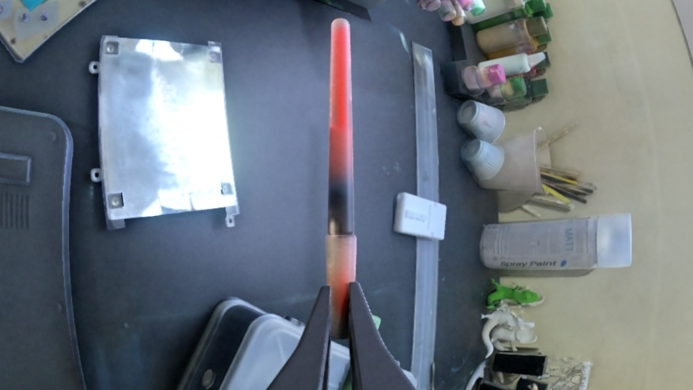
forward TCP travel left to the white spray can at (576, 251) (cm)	14.0
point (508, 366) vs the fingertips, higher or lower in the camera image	lower
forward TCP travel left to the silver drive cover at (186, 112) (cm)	8.3
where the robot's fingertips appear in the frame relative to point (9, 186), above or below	below
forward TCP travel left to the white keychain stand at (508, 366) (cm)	7.8
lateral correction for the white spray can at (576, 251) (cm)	right 28.0
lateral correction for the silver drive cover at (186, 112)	left
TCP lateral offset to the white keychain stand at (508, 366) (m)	right 0.234
